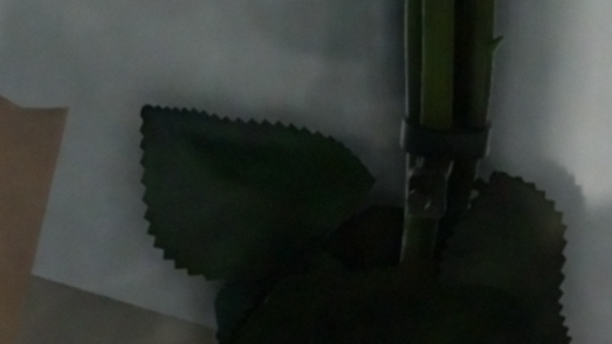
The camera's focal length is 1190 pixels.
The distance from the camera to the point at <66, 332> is 263 millimetres.
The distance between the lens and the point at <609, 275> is 250 millimetres.
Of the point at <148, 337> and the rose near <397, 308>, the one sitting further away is the point at <148, 337>.
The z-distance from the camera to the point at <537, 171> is 244 millimetres.
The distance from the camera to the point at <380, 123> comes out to 244 millimetres.
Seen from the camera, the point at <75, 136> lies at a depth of 249 millimetres.
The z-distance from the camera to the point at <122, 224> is 254 millimetres.
